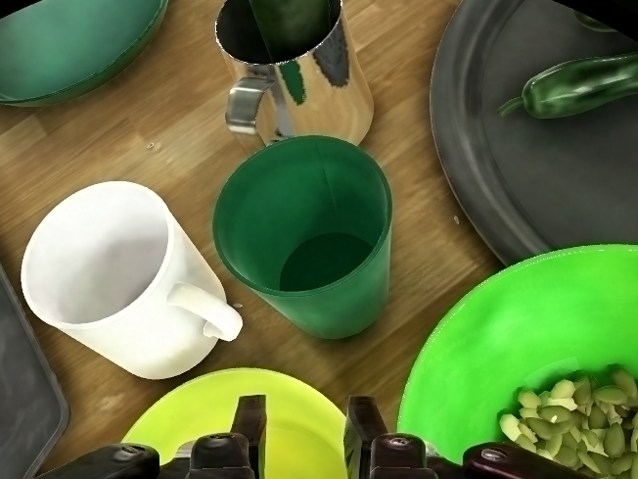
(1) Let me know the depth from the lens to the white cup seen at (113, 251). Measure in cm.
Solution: 33.4
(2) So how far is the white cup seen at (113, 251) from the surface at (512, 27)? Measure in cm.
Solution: 26.8
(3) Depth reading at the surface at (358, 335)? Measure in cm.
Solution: 32.7
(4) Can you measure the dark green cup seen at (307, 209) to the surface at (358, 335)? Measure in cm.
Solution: 6.8
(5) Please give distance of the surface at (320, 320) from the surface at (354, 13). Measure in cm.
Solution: 23.7
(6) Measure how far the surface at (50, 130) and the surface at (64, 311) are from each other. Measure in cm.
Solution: 18.8
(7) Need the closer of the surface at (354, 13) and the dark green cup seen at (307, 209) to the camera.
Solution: dark green cup seen at (307, 209)
